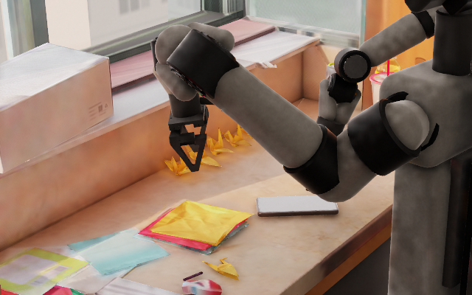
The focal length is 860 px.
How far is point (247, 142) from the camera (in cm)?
213.3
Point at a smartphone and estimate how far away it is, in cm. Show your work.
Position in the image: (273, 206)
Edge pixels: (256, 207), (336, 204)
Apparent size = √((336 − 256)² + (207 − 204)²) = 80 px
Physical size ≈ 17.0 cm
Depth = focal length × physical size / apparent size = 860 × 17.0 / 80 = 182.8 cm
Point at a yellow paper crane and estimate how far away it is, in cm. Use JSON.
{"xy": [221, 268], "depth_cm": 157.9}
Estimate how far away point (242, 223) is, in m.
1.75
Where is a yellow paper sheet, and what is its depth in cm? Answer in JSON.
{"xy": [203, 214], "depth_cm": 177.1}
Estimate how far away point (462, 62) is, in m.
1.26
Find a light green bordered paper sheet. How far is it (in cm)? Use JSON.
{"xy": [44, 264], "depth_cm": 161.0}
